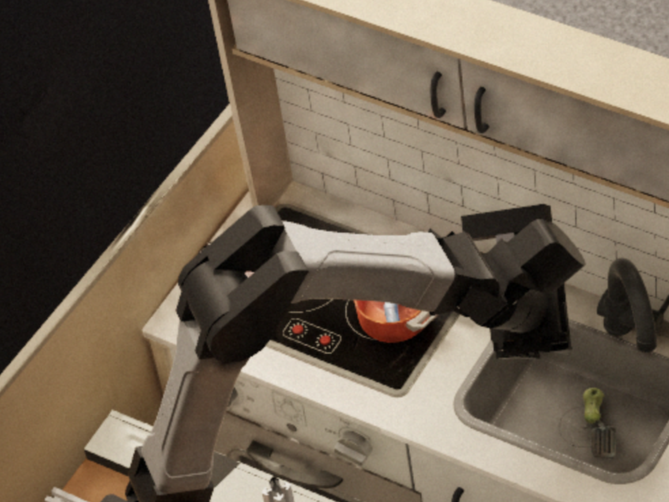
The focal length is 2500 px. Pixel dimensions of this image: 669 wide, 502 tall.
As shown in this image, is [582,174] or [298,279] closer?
[298,279]

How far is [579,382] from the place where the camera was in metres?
2.79

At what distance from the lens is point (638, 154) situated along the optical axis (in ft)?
8.09

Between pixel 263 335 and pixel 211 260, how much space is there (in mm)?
86

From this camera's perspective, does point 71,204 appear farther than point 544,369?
Yes

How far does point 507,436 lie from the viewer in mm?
2672

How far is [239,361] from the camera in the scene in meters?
2.37

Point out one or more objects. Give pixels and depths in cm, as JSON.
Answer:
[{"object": "oven knob", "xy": [352, 449], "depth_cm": 275.4}, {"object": "green toy", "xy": [590, 397], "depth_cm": 274.9}]

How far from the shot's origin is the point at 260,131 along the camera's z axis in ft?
9.28

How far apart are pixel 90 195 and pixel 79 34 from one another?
0.25 m

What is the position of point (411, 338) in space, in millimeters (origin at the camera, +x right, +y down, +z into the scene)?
(85, 96, 2772)

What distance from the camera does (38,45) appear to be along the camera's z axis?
10.051 ft

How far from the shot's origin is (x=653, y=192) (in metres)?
2.50

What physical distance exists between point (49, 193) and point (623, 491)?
3.106 ft

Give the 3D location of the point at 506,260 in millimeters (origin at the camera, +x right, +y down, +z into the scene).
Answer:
(171, 9, 2487)

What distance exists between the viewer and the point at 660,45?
153.65 inches

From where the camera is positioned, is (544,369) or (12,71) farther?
(12,71)

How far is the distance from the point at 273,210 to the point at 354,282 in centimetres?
10.4
